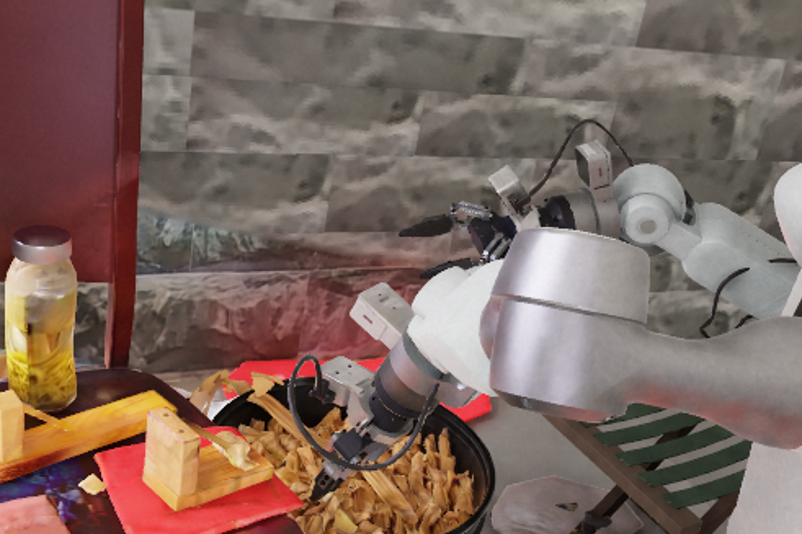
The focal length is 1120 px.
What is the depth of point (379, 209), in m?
2.03
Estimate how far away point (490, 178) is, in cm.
128.3
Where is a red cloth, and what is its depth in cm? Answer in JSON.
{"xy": [177, 531], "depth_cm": 101.7}
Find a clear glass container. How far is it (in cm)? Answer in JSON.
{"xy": [46, 294], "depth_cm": 109.5}
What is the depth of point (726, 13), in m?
2.19
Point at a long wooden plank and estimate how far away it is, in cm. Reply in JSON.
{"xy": [22, 458], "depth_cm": 105.7}
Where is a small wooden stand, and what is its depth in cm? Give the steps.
Location: (170, 459)
Edge pixels: (179, 510), (214, 434)
Span in pixels = √((214 - 179)² + (510 - 434)²) = 84 px
True span ≈ 7.8 cm
Distance from the camera = focal length · true span / span in pixels = 1120 · 7.8 / 84 = 104.0 cm
